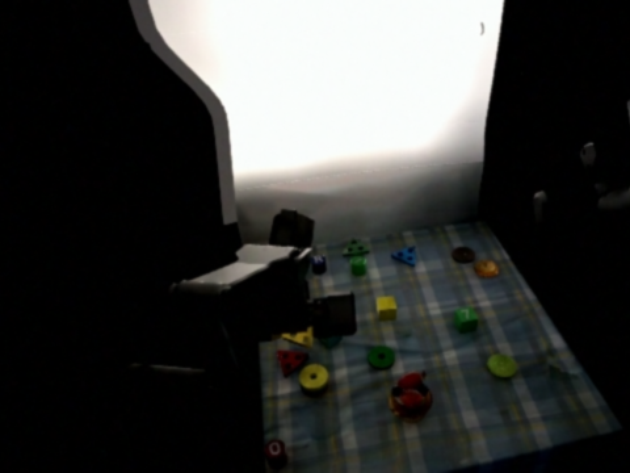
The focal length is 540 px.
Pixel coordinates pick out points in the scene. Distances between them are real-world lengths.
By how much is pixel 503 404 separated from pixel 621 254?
655mm

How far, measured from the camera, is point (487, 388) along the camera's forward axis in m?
0.803

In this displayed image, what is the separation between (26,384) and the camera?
84.5 cm

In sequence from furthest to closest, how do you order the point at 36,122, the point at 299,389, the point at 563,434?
the point at 36,122, the point at 299,389, the point at 563,434

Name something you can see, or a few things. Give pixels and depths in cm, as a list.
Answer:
- strawberry cupcake (419, 400): 72.5 cm
- light green round cookie (508, 365): 82.3 cm
- red cylinder (273, 450): 73.1 cm
- red triangle (293, 368): 86.0 cm

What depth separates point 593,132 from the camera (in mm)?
1129

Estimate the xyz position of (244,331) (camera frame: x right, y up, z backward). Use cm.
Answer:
(-9.6, -13.2, -75.5)

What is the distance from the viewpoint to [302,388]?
0.820 m

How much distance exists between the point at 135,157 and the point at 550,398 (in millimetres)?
863

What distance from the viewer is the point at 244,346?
149.7 cm

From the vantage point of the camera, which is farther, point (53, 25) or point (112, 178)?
point (112, 178)

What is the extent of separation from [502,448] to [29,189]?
84.9cm

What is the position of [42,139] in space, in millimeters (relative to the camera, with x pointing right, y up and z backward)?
(-456, 162, -942)

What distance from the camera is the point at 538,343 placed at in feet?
2.810

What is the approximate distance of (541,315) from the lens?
90.1 centimetres

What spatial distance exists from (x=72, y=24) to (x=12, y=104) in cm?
16.3

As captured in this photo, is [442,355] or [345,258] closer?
[442,355]

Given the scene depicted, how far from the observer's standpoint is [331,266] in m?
1.050
